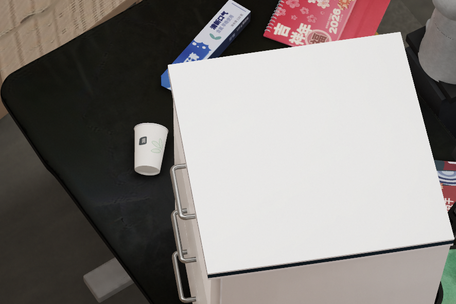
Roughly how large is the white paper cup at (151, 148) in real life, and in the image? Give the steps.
Actual span ~ 10.4 cm
Opposite edges: (151, 123), (151, 175)
Span in the image = 175 - 123 = 52 px
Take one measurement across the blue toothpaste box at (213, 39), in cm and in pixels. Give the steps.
Actual span ~ 6.2 cm
Opposite edges: (202, 29), (224, 49)
Span in the image = sqrt((224 - 202)**2 + (49 - 29)**2) = 30 px
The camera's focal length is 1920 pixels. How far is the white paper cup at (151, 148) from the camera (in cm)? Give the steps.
Depth = focal length * actual span / span in the image = 1920 * 10.4 / 52 = 384.0 cm
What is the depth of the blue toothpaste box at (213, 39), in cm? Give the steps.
Depth = focal length * actual span / span in the image = 1920 * 6.2 / 30 = 396.8 cm
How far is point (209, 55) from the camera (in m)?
3.82
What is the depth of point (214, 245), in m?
3.04
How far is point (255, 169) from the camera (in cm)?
310.3
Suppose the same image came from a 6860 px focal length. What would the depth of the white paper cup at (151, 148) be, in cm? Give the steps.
Depth = focal length * actual span / span in the image = 6860 * 10.4 / 52 = 1372.0 cm
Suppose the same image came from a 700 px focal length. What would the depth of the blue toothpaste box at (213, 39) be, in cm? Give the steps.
Depth = focal length * actual span / span in the image = 700 * 6.2 / 30 = 144.7 cm
